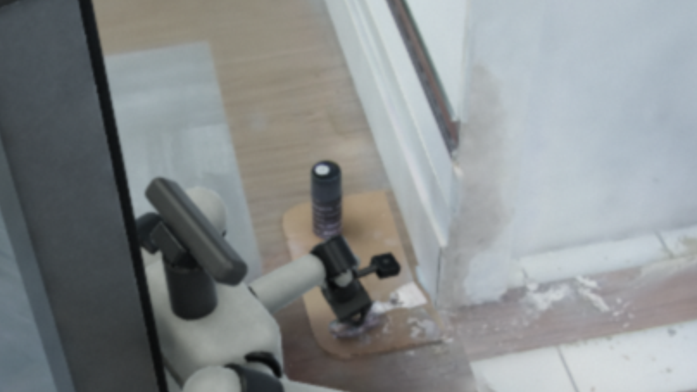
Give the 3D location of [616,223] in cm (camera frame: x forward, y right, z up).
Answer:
(239.1, 53.8, -5.5)

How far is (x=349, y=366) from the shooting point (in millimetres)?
2209

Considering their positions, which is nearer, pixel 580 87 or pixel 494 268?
pixel 580 87

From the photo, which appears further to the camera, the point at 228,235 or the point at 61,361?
the point at 228,235

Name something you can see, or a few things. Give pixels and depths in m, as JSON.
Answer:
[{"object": "dark grey spray can", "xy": [321, 225], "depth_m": 2.400}, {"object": "stained putty knife", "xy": [408, 296], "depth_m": 2.241}]

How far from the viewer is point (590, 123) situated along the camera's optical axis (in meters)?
2.168

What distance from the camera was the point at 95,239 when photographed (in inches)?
48.61

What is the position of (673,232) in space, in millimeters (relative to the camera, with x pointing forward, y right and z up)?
(2445, 667, -74)

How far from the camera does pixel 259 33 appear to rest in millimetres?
2905

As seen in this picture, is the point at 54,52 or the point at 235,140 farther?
the point at 235,140

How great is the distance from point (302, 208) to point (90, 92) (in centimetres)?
139.1

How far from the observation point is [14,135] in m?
1.089

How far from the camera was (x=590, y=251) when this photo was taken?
7.906ft

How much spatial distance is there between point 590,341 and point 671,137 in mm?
413

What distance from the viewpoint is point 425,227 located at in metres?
2.266

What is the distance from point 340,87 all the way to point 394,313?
0.679 m

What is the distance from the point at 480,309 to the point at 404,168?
1.041 feet

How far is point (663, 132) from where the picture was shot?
7.311 feet
